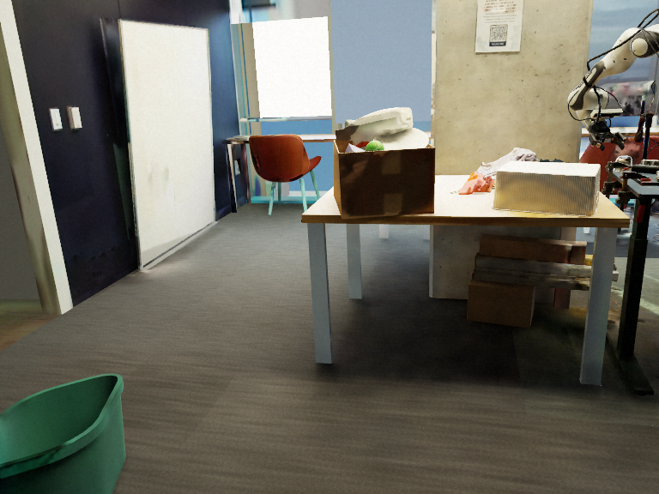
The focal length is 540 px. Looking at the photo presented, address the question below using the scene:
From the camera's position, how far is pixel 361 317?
3022 millimetres

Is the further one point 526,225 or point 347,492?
point 526,225

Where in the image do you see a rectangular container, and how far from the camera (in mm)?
(534, 194), 2124 mm

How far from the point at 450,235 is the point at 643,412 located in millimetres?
1340

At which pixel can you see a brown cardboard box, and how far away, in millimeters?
[397,191], 2162 millimeters

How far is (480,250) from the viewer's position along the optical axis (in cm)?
299.1

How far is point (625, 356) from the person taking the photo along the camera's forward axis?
2420 millimetres

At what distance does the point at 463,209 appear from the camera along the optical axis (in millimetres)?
2244

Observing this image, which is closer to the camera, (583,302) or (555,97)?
(555,97)

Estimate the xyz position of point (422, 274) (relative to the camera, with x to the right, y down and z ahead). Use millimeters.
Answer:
(619, 185, 3619)

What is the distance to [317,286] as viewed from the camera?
2446 millimetres

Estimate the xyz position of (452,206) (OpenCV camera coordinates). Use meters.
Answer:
(0.522, -0.173, 2.310)

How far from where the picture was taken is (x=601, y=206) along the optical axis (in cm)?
219.3

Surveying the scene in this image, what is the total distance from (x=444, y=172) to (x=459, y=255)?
485 mm

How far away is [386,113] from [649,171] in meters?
1.11

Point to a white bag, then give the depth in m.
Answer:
[365, 132], 2.323 m

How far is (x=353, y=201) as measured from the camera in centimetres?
216.2

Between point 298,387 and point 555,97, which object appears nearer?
point 298,387

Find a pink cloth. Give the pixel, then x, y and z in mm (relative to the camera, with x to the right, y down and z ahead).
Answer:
[480, 183], at (693, -294, 2508)

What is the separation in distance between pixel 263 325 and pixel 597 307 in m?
1.65

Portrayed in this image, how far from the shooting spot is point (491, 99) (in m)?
2.84
